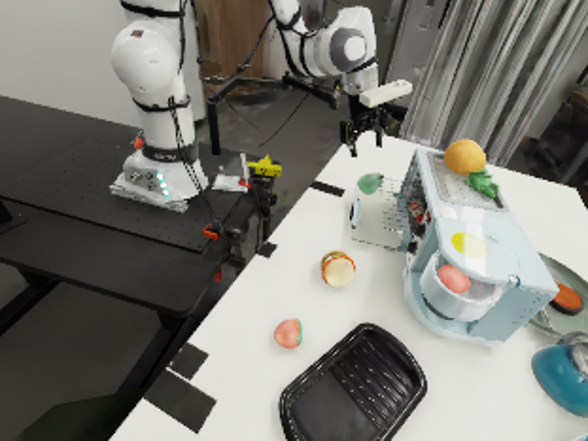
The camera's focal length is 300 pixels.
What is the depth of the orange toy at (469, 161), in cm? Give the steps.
True size ≈ 16.3 cm
Endpoints: (451, 143), (499, 192)
Apparent size = √((499 − 451)² + (192 − 143)²) = 69 px
Depth = focal length × true size ÷ apparent size = 300 × 16.3 ÷ 69 = 70.9 cm
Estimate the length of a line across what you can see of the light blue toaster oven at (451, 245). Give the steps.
True size ≈ 24.9 cm
Endpoints: (404, 283), (495, 211)
Apparent size = √((495 − 404)² + (283 − 211)²) = 116 px
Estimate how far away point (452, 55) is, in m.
2.058
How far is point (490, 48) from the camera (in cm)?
198.5
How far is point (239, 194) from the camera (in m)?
0.861
